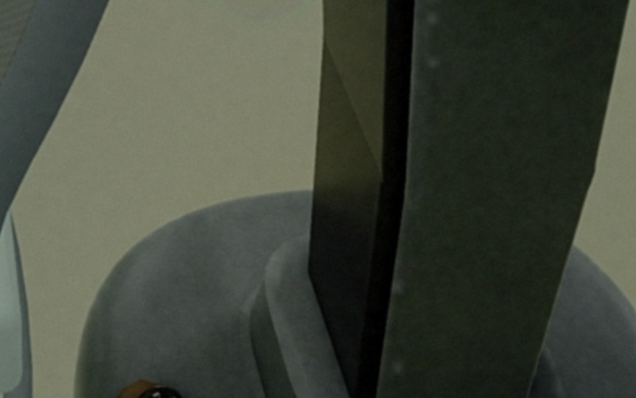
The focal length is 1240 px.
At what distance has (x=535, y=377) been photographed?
3.320 ft

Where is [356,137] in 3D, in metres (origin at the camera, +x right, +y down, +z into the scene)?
(0.025, -0.040, 0.822)

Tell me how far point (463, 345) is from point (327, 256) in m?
0.144

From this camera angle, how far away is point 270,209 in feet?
3.977

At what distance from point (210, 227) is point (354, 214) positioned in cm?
34.8

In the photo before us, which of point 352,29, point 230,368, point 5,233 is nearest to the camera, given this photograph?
point 5,233

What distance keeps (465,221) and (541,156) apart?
6.3 centimetres

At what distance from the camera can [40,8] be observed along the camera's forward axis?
1.497ft

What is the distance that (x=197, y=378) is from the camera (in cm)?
104.6

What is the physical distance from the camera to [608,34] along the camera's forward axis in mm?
691

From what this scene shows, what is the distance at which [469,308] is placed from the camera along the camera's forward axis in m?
0.845

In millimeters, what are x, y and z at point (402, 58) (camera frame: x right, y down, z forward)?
(47, -79, 701)

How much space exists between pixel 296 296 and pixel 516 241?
0.897 ft

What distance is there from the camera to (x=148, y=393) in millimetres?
1015

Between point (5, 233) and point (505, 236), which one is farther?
point (505, 236)

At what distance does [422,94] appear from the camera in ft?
2.269

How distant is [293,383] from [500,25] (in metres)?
0.403

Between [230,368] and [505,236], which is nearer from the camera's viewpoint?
[505,236]

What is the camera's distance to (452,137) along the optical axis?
719 mm

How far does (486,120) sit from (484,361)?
0.243m

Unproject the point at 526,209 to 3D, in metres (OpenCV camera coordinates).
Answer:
(0.130, 0.007, 0.784)

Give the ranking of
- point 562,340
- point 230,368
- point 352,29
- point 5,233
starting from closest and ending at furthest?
point 5,233
point 352,29
point 230,368
point 562,340

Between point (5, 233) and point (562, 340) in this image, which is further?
point (562, 340)
